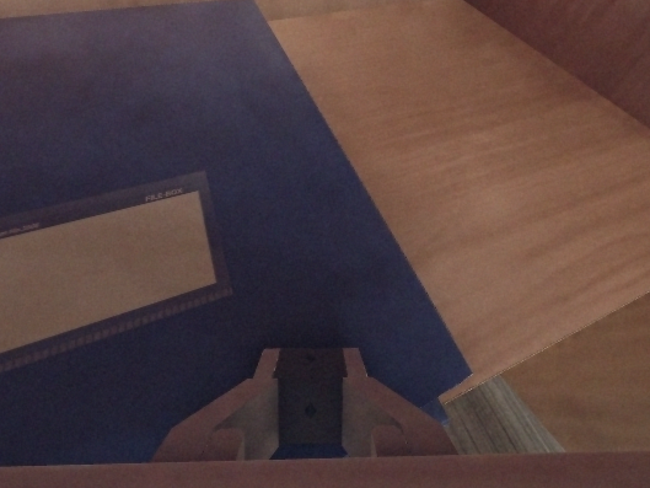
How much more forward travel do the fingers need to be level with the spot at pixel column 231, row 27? 133 millimetres along the approach axis.
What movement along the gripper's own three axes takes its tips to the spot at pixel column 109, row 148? The move is 101 millimetres to the left, 81 millimetres up and 57 millimetres forward.
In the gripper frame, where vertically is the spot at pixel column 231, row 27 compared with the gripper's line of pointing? The spot at pixel column 231, row 27 is 187 millimetres up.
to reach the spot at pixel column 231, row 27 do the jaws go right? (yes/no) No.
